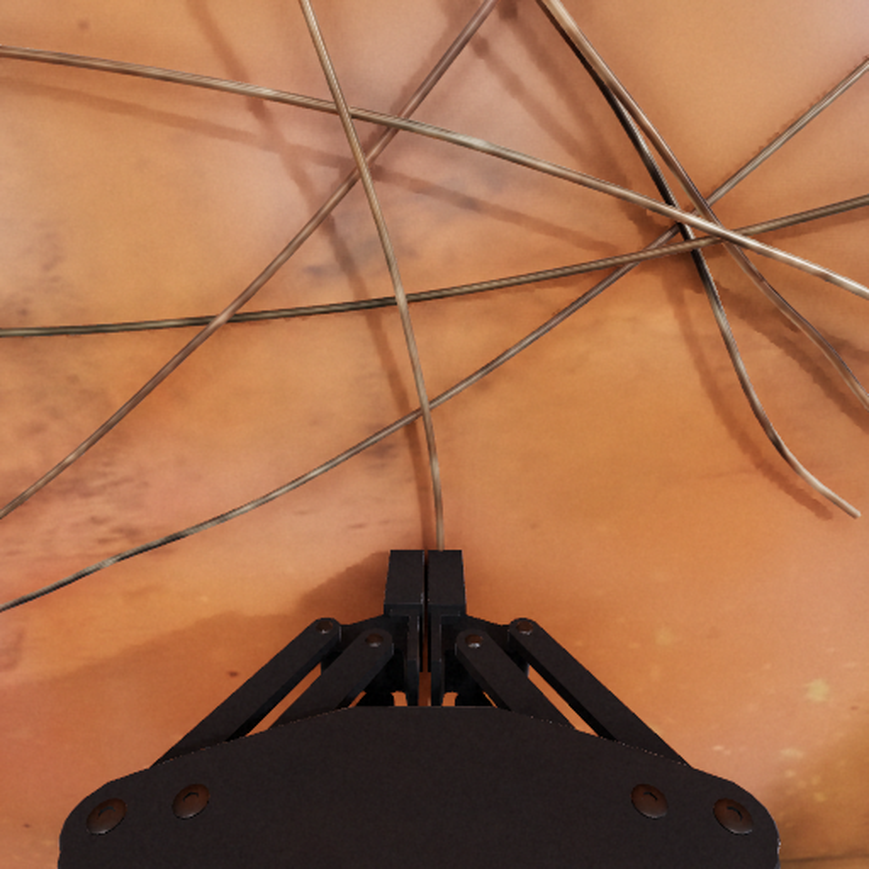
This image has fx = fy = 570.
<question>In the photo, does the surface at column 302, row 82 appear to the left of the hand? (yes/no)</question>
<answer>yes</answer>
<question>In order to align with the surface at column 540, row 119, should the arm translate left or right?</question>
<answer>right</answer>
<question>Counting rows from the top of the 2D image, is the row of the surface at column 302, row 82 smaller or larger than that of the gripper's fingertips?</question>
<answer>smaller</answer>
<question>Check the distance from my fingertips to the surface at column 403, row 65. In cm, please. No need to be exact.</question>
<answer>around 11cm</answer>
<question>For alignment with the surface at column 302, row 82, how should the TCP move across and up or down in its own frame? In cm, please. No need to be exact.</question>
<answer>left: 2cm, up: 10cm</answer>
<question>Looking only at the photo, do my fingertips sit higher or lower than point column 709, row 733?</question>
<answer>higher</answer>
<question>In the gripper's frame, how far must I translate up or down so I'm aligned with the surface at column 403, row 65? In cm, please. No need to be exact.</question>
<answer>up: 11cm</answer>
